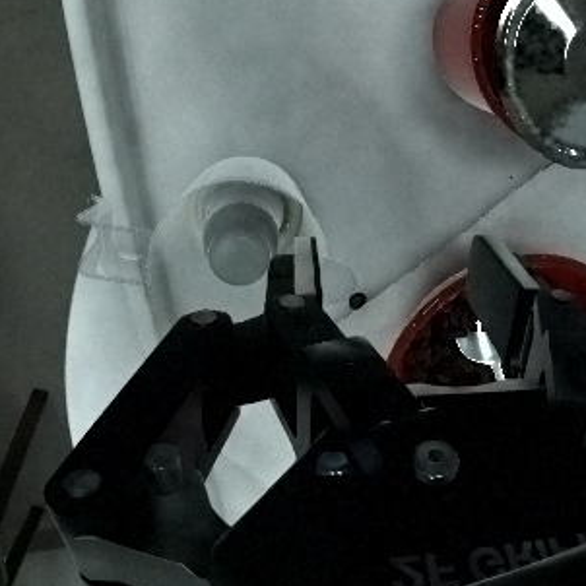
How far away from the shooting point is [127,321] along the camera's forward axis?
0.36 m

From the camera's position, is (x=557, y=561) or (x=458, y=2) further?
(x=458, y=2)

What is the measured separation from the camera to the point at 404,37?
0.28 metres

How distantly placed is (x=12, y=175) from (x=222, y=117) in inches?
35.54

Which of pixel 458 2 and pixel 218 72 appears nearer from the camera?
pixel 458 2

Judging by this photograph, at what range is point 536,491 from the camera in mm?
74

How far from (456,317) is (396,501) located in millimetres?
289

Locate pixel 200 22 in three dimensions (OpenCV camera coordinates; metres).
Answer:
(-0.048, -0.143, 0.273)

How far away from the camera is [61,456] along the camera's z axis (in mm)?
1350

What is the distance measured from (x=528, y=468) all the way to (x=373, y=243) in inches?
10.32

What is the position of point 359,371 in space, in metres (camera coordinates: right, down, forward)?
(0.011, 0.013, 0.092)

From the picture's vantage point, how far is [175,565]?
0.231 feet

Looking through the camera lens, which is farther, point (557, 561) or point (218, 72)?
point (218, 72)

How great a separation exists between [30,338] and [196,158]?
1.05m

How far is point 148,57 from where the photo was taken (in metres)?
0.28

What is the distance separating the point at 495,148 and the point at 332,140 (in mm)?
97

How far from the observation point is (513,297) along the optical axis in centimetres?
13.2

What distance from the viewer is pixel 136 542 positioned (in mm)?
73

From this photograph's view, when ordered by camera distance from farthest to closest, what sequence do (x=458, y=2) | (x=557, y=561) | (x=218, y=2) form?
(x=218, y=2) → (x=458, y=2) → (x=557, y=561)

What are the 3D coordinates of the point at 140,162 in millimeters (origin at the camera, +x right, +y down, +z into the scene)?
(-85, -73, 304)

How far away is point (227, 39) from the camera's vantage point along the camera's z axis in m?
0.28

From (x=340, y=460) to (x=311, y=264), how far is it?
0.221 ft

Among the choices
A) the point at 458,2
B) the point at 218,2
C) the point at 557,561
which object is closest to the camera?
the point at 557,561
